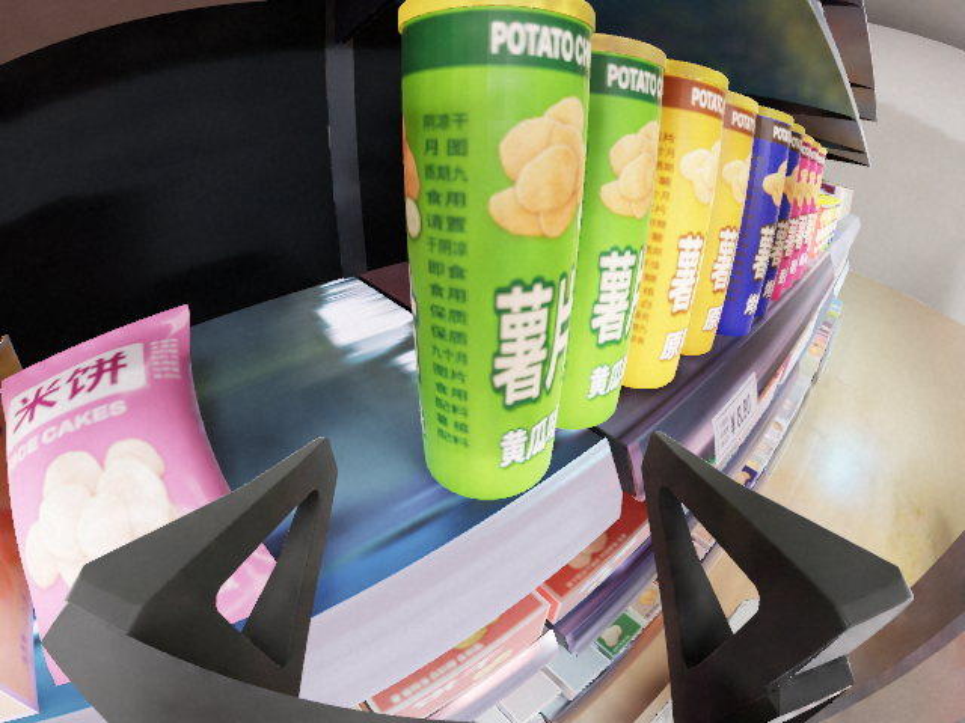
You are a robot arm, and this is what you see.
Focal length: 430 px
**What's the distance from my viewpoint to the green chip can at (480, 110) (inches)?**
4.4

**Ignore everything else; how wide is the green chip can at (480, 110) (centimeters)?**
6.3

